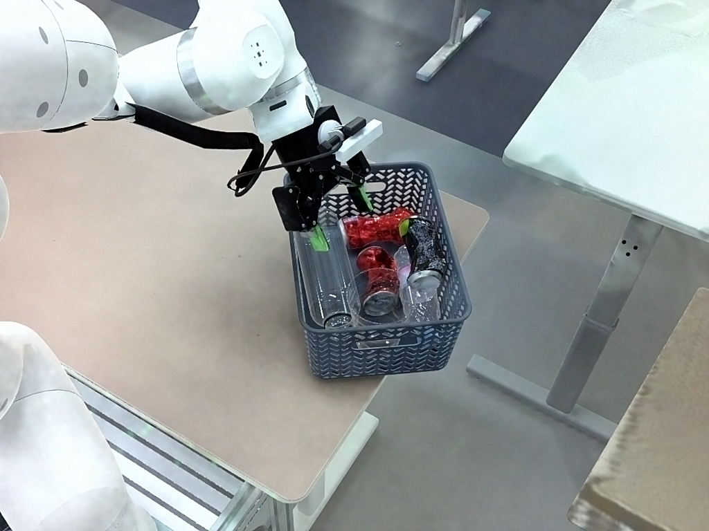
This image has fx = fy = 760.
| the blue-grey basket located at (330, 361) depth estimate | 102 cm. |
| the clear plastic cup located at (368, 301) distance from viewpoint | 107 cm. |
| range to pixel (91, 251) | 120 cm. |
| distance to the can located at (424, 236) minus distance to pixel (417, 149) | -158 cm. |
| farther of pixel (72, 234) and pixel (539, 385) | Pixel (539, 385). |
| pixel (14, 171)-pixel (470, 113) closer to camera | Pixel (14, 171). |
